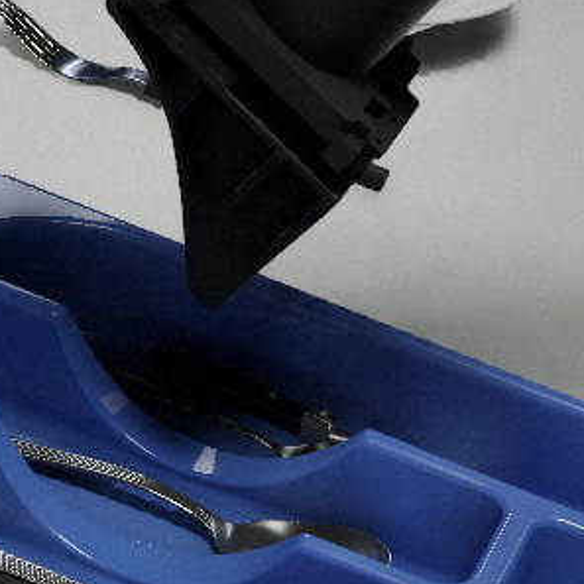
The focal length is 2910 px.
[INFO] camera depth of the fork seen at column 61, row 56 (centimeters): 130.2
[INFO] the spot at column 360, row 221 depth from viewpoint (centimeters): 124.7
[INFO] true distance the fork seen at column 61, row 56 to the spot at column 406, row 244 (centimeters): 18.5
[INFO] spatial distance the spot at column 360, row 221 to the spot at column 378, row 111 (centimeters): 29.0
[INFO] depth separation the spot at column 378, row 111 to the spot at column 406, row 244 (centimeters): 28.1
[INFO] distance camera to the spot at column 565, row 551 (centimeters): 102.0
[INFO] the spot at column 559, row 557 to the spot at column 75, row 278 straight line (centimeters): 22.4
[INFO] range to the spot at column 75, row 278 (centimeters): 111.8
